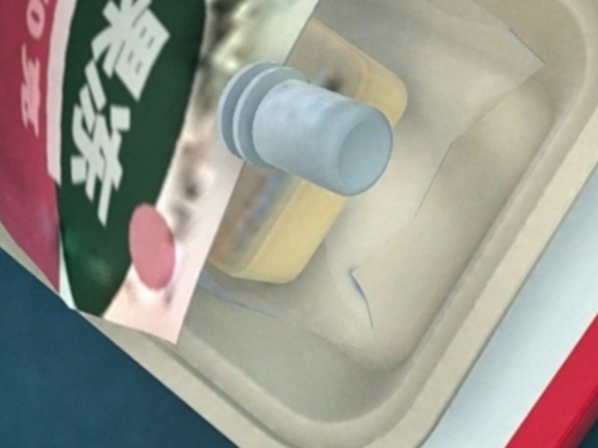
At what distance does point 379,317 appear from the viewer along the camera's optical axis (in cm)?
27.4

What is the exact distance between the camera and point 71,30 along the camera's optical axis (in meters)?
0.237

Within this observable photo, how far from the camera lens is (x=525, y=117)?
0.880 ft

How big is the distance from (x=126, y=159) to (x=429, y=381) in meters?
0.077

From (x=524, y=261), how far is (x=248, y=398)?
69 millimetres

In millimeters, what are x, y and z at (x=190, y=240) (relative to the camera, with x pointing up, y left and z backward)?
(-3, 22, -223)

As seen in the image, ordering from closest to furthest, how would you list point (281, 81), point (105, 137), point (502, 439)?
point (281, 81)
point (105, 137)
point (502, 439)

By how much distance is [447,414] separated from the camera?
26.1 centimetres

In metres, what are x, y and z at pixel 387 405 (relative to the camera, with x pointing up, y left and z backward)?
(-0.038, -0.018, -0.232)

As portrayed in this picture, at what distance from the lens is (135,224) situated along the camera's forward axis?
230mm

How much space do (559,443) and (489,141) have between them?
0.073 m

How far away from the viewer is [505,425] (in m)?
0.255

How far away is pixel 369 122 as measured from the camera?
0.197 m

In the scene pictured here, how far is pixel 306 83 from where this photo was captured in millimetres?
208

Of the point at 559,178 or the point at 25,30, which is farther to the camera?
the point at 25,30

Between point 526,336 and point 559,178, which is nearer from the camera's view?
point 559,178

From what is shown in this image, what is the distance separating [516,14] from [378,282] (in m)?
0.072

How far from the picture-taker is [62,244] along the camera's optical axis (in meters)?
0.245

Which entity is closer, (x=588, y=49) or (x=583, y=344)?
(x=588, y=49)

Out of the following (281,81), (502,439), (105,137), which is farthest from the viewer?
(502,439)

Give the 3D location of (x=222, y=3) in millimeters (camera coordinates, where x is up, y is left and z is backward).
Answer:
(45, 16, -229)

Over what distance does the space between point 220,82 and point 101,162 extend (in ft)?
0.105

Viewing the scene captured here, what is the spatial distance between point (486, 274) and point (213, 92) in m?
0.067
